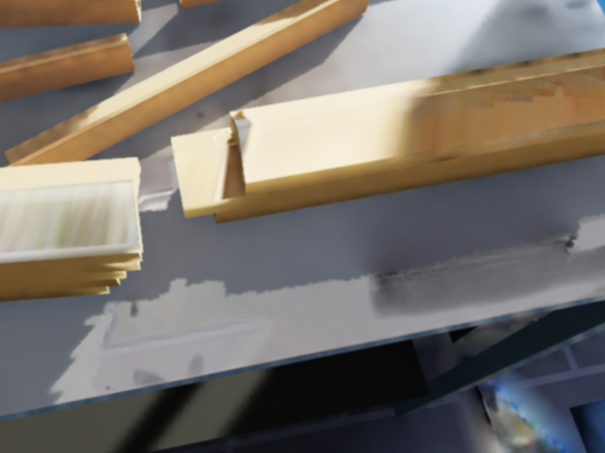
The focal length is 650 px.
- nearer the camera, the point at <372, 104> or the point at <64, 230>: The point at <64, 230>.
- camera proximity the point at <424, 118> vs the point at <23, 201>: The point at <23, 201>.
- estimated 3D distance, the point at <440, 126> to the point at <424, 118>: 16mm.
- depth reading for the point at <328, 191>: 562mm.
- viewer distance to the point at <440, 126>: 526mm.
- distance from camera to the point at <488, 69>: 559mm.
